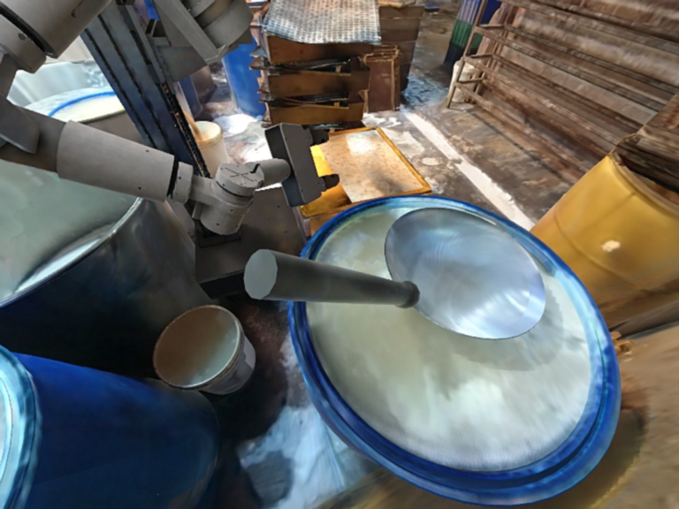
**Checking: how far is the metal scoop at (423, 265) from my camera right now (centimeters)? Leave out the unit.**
51.4

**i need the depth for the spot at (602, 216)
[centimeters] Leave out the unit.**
91.3

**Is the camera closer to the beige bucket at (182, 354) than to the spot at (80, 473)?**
No

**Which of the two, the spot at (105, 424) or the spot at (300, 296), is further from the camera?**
spot at (105, 424)

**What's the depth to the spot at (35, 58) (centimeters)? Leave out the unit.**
24.2

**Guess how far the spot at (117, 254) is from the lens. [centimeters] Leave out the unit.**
73.8

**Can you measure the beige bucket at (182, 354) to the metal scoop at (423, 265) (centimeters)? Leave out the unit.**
92.9

